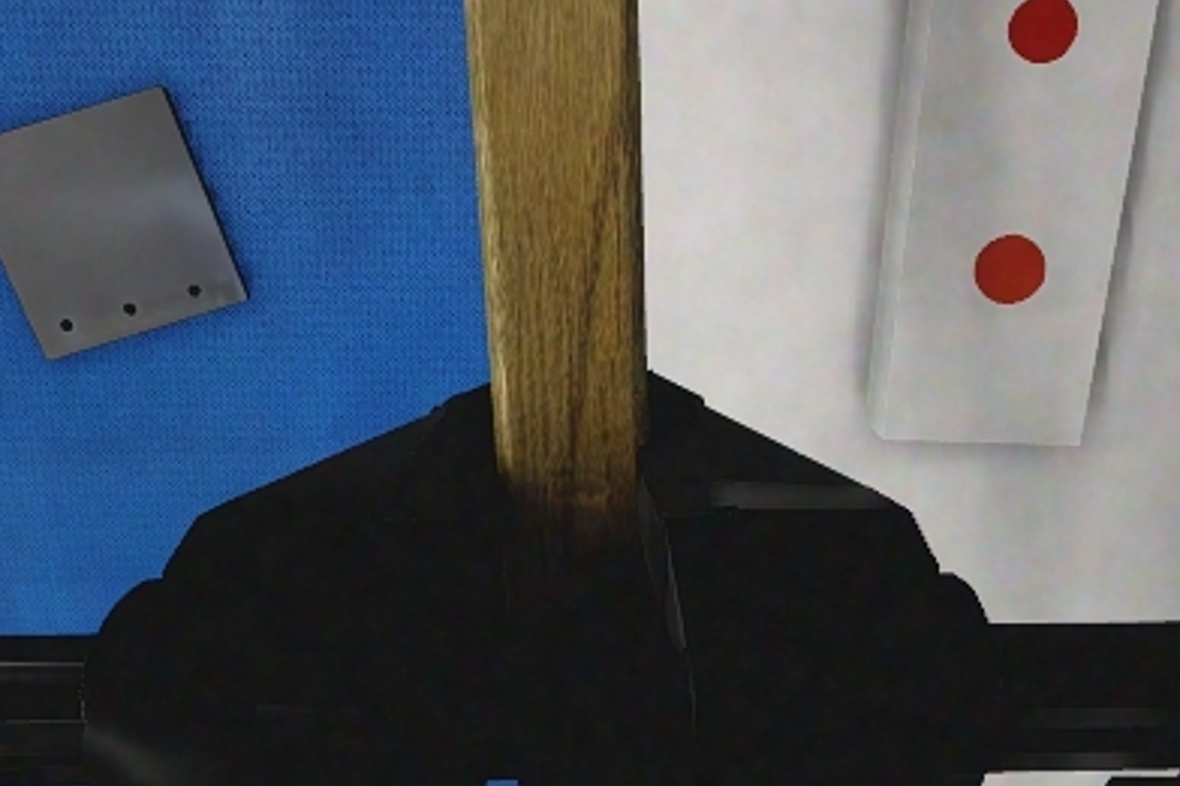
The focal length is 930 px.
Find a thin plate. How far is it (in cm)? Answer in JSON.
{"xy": [79, 257], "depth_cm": 26.3}
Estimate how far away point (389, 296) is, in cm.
27.2
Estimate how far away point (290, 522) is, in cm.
9.0
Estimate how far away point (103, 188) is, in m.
0.258
